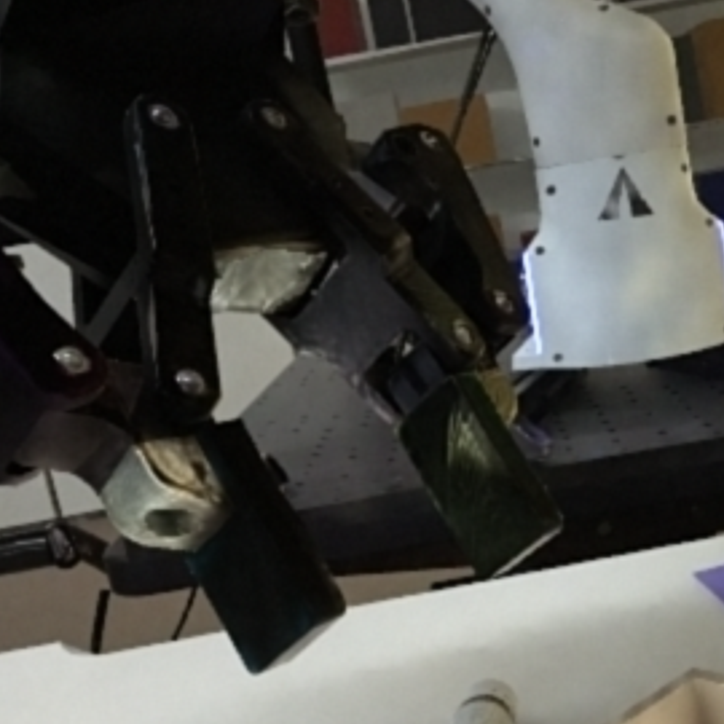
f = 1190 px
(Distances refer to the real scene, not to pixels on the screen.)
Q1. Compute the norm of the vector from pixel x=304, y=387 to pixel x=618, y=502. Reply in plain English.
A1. Roughly 58.1 cm.

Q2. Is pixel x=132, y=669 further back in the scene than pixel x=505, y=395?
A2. yes

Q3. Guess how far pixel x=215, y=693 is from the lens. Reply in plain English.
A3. 57.3 cm, roughly.

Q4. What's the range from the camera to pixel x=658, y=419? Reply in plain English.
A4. It's roughly 78.5 cm from the lens.

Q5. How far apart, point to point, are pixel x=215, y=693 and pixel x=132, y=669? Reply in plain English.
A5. ~7.6 cm

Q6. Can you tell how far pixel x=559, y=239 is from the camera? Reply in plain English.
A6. The depth is 82.7 cm.

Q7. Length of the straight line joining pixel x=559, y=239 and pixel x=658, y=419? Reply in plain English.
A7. approx 14.5 cm

